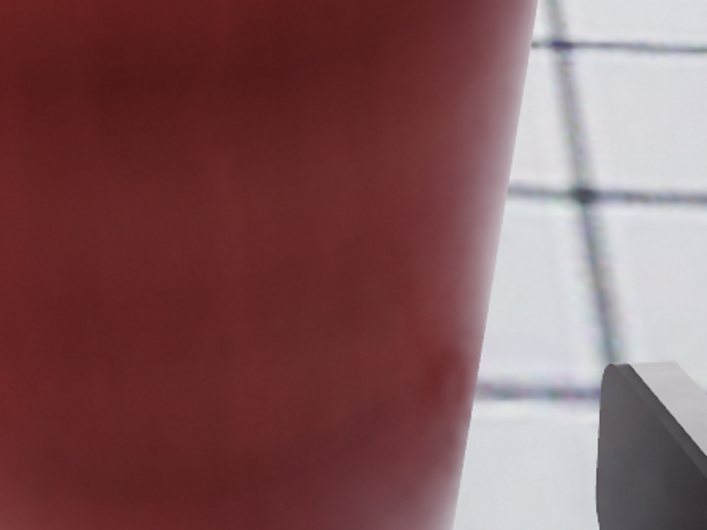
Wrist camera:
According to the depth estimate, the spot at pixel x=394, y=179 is 79 mm from the camera.
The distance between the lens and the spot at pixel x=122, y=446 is 86 mm.
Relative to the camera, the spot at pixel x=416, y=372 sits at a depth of 95 mm.
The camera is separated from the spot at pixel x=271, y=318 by 81 mm.
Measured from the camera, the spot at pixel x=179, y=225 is 73 mm away.
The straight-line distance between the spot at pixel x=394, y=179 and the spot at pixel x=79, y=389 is 24 mm.
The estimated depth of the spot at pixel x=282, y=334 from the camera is 82 mm.
